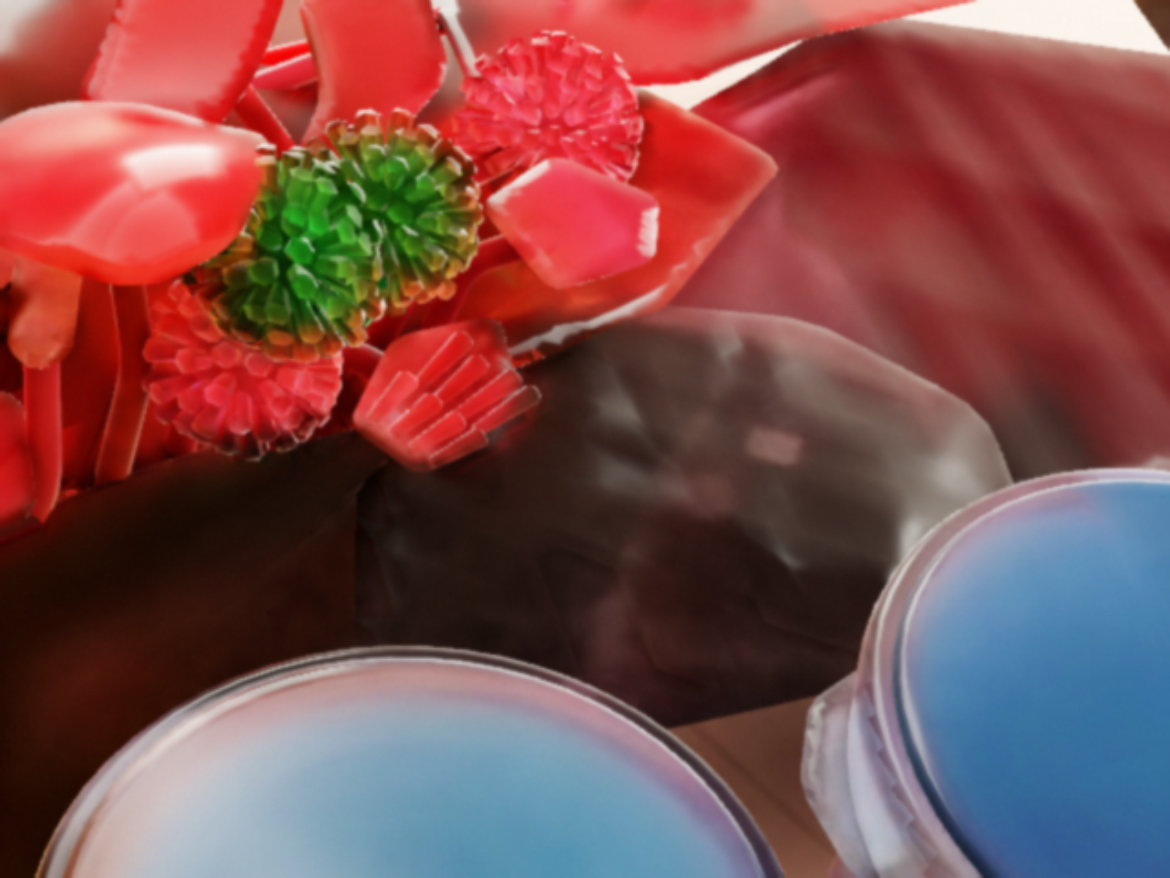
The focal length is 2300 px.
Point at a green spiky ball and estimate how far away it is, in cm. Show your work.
Position in the image: (306, 242)
Edges: (252, 347), (347, 182)
Size in the image = sqrt((347 - 252)**2 + (347 - 182)**2) = 190 px
True size ~ 6.8 cm
Distance from the camera = focal length * true size / size in the image = 2300 * 6.8 / 190 = 82.3 cm
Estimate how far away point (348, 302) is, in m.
0.811
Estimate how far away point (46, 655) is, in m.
0.936
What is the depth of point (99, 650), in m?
0.958
